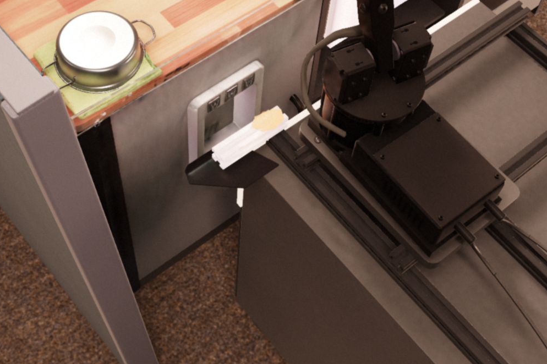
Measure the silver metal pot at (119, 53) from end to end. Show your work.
Real size ≈ 9.2 cm
Endpoints: (57, 35), (137, 71)
Size in the image = sqrt((137 - 57)^2 + (71 - 35)^2) = 88 px
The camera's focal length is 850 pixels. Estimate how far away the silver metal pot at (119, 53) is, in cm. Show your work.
Depth = focal length * real size / size in the image = 850 * 9.2 / 88 = 88.9 cm
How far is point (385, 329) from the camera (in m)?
0.86
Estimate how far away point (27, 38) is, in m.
0.95
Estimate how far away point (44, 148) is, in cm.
65.2
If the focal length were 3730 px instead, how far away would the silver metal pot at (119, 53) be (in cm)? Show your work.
Depth = focal length * real size / size in the image = 3730 * 9.2 / 88 = 390.0 cm
